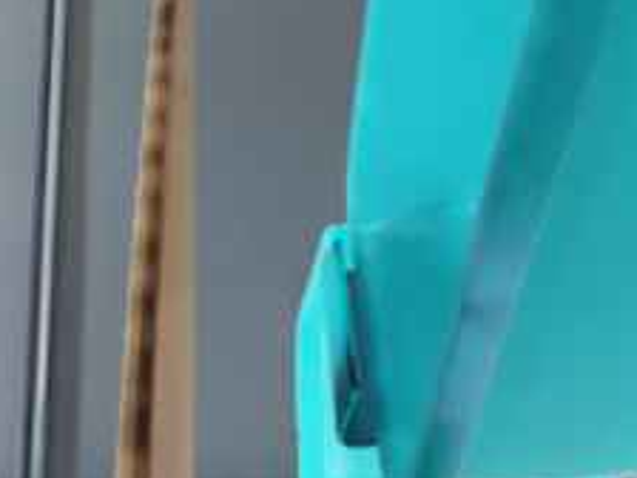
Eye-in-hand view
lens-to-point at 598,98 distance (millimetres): 174
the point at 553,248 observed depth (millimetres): 201
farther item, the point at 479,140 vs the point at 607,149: point at 479,140
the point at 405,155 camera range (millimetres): 352
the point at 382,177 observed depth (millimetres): 356
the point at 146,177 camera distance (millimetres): 98
